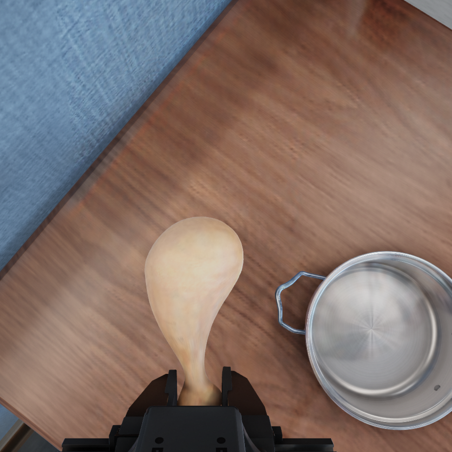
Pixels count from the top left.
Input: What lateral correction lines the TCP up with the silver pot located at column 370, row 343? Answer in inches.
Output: 4.2 in right, approximately.
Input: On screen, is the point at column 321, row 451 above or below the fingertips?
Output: The point at column 321, row 451 appears below the fingertips in the image.
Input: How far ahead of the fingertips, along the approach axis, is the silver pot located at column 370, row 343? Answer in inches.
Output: Something like 2.5 in.
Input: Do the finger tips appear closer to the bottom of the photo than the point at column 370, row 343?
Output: Yes.
